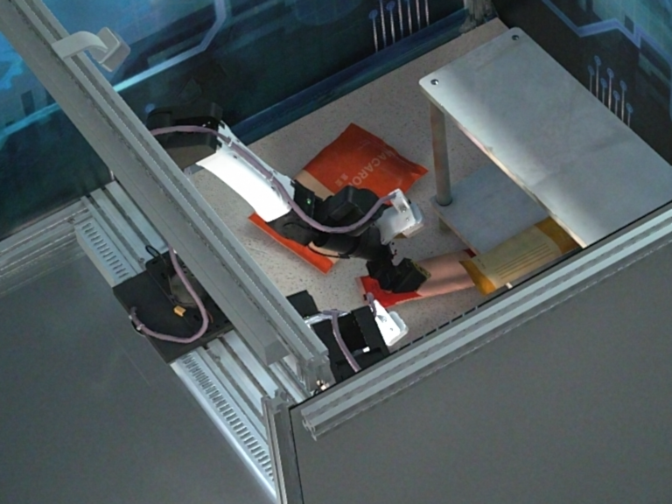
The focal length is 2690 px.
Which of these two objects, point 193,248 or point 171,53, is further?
point 171,53

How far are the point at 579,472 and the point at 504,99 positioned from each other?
2.739ft

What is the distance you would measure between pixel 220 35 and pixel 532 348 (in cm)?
139.3

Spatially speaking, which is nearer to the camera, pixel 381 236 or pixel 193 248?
pixel 193 248

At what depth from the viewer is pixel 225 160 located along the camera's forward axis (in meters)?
4.14

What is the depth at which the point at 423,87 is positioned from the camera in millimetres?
4264

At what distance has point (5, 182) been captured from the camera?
14.803ft

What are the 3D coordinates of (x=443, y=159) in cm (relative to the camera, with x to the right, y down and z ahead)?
(17.5, -15.0, 439.0)

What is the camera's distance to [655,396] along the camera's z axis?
3578 millimetres

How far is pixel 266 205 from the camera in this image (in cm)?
421.6

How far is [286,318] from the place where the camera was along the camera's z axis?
10.366 feet

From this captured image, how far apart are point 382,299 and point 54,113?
2.057 feet

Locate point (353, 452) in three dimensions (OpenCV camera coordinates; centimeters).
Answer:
(2.2, 24.4, 326.6)

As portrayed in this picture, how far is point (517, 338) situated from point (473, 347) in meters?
0.11

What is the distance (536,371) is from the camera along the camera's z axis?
3375 millimetres

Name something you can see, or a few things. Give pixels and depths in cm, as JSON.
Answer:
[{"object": "yellow pasta bag", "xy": [483, 269], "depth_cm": 435.3}]

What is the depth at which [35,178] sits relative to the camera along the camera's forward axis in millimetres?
4545

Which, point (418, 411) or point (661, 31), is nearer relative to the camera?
point (418, 411)
